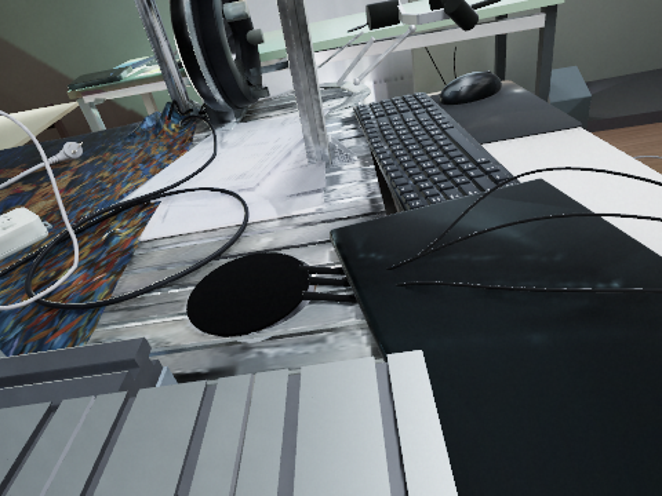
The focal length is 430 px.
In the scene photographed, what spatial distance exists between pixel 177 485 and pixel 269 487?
37 millimetres

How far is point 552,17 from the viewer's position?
4.911 ft

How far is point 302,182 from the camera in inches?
21.11

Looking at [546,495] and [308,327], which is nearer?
[546,495]

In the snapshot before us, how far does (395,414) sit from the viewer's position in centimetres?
17.7

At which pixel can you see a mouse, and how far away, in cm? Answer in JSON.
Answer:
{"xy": [475, 86], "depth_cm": 71.1}

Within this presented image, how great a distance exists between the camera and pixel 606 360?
0.816 feet

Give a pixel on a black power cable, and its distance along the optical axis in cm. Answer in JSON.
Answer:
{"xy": [204, 262], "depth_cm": 42.1}

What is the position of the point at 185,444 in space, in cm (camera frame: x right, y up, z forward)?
(-6.0, -8.1, 17.7)

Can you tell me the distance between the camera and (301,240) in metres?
0.436

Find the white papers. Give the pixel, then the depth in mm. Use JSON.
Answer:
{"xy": [269, 193], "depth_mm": 530}

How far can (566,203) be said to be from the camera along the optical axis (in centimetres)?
38.3

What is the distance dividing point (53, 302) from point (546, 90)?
1752 mm

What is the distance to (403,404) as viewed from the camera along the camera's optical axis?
17.4 cm

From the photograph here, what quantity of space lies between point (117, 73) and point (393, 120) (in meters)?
1.402

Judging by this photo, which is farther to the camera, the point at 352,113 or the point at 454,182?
the point at 352,113

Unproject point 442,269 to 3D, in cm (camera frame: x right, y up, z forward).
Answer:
(8.5, -1.6, 33.1)

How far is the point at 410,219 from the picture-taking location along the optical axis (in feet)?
1.288

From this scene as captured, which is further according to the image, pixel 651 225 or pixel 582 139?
pixel 582 139

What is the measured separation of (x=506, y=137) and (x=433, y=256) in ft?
1.051
